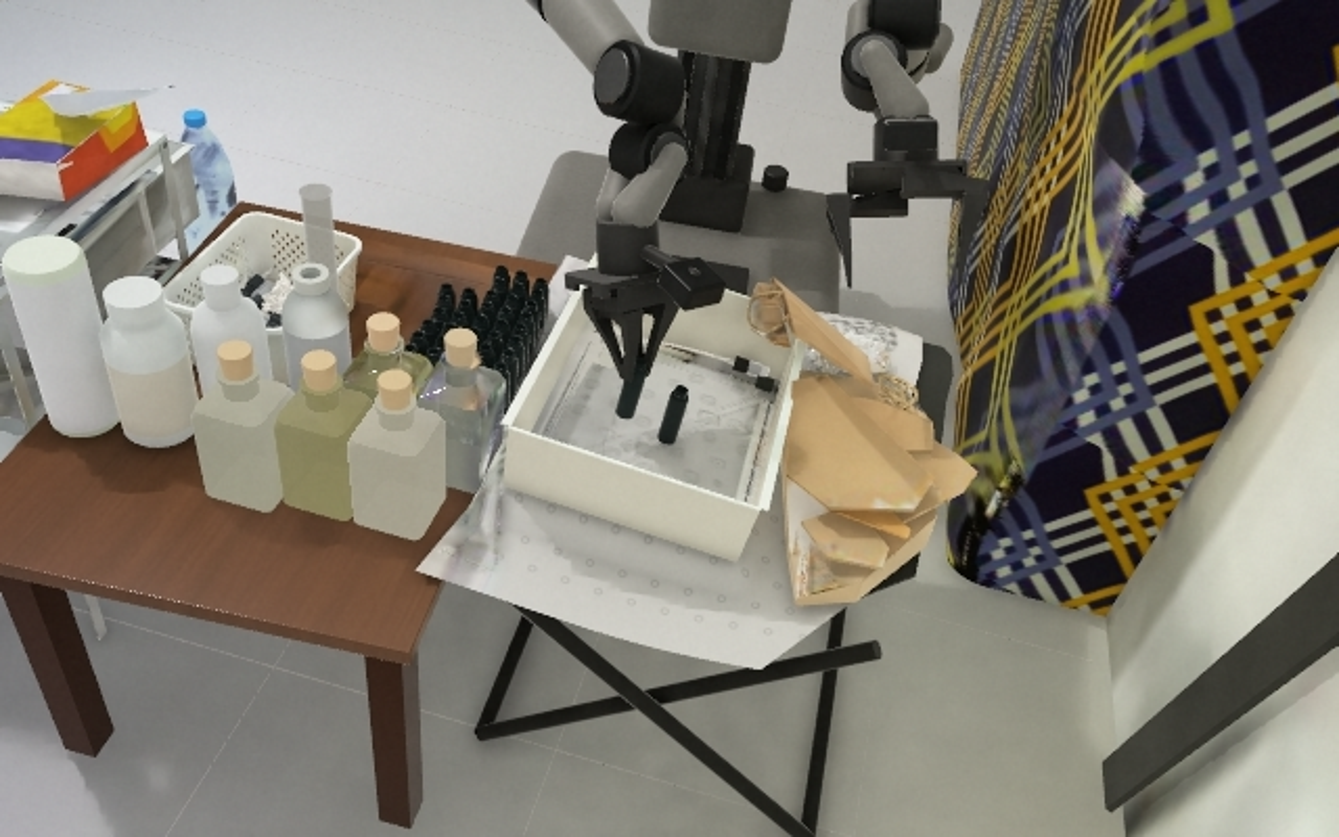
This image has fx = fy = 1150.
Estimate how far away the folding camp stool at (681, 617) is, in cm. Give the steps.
Actual size ≈ 37.9 cm
Edge pixels: (437, 543), (843, 667)
Apparent size = sqrt((843 - 437)^2 + (667 - 543)^2) = 425 px
Depth = focal length * actual size / apparent size = 1150 * 37.9 / 425 = 102.6 cm
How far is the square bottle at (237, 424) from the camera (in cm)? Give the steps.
Actual size ≈ 6.7 cm
Edge pixels: (190, 419), (274, 429)
Apparent size = sqrt((274 - 190)^2 + (429 - 419)^2) = 85 px
Depth = focal length * actual size / apparent size = 1150 * 6.7 / 85 = 90.6 cm
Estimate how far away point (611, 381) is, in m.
1.166
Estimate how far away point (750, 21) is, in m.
1.377
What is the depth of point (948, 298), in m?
2.009
